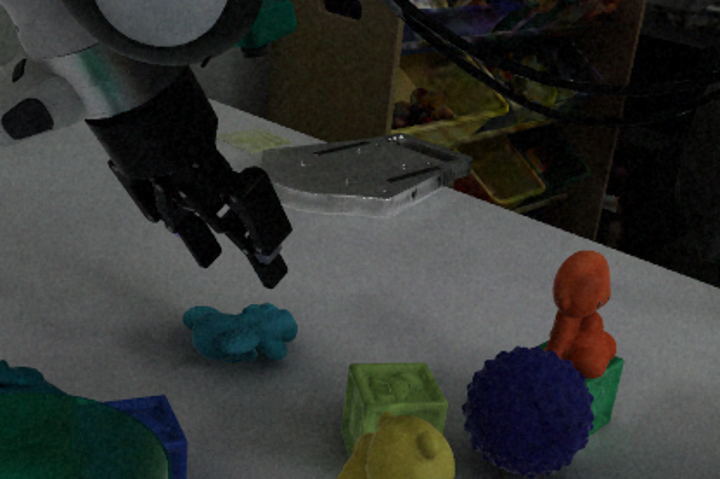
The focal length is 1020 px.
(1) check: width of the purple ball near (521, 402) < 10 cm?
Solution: yep
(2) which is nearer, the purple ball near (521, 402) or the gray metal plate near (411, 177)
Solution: the purple ball
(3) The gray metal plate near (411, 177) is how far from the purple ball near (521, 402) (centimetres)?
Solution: 56.8 cm
